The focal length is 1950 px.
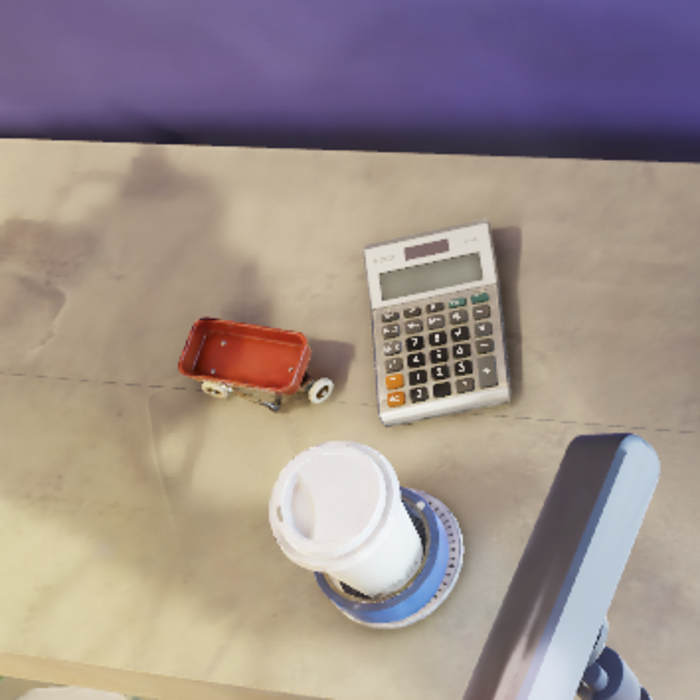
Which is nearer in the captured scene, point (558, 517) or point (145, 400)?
point (558, 517)

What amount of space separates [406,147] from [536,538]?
83.1cm

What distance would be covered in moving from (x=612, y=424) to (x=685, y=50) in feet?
0.904

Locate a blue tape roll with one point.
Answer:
[404, 598]

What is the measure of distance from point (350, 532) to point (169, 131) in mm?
522

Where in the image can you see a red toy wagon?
(240, 343)

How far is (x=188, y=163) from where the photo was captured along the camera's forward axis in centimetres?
163.1

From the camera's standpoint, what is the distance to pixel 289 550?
1.301 metres

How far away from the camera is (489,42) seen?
1437 mm

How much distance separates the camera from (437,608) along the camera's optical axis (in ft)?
4.517

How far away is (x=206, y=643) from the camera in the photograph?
1.428m

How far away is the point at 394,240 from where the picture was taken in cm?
149.2

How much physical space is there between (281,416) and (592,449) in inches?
26.88

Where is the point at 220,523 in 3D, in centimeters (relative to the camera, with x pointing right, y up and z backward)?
(-9.6, -12.8, -146.8)

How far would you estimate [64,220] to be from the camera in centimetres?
164.9

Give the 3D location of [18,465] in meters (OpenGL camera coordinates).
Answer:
(-0.259, -0.090, -1.554)

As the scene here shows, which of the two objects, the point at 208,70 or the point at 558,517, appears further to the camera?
the point at 208,70

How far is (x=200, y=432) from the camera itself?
4.952 feet

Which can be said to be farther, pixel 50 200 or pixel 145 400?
pixel 50 200

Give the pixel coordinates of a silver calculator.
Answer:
(455, 301)
